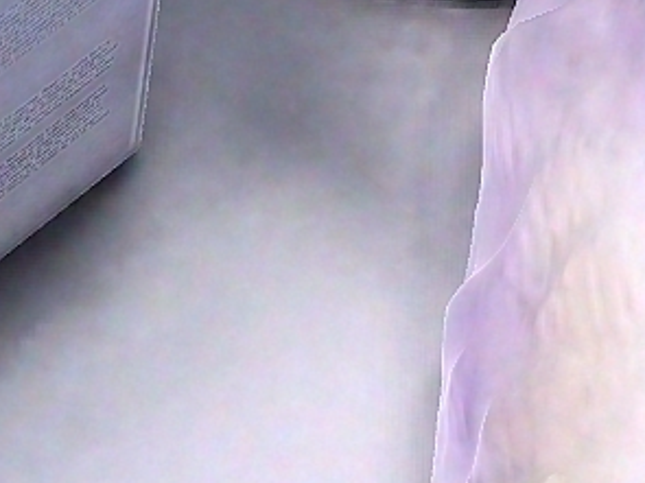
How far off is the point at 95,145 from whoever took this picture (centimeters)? 57.2
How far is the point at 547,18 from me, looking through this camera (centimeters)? 57.4
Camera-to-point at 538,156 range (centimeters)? 55.6
